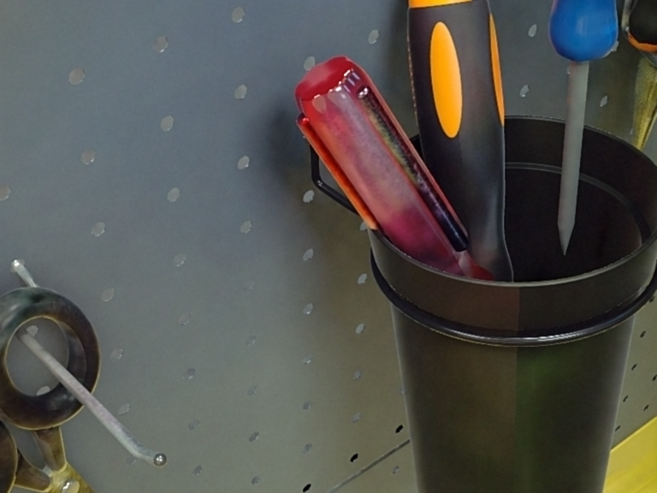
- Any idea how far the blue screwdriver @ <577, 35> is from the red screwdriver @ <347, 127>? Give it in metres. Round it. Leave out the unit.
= 0.06
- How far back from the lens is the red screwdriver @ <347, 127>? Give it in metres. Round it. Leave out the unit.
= 0.31
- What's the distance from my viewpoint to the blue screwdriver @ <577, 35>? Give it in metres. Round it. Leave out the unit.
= 0.30
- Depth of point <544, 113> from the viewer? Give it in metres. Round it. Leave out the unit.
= 0.45
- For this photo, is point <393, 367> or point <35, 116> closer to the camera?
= point <35, 116>
